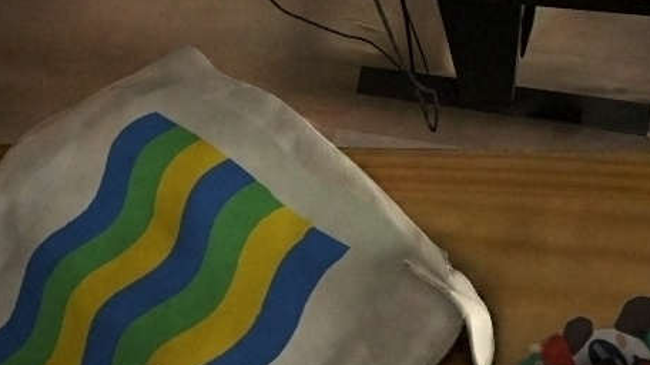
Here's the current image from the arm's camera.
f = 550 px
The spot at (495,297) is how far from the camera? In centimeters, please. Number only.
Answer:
28
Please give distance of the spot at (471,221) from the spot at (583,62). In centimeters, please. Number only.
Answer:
105
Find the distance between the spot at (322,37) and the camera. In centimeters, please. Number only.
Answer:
137
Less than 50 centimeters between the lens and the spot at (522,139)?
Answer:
No
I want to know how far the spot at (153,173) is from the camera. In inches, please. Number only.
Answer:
13
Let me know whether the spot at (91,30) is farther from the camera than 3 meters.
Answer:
No
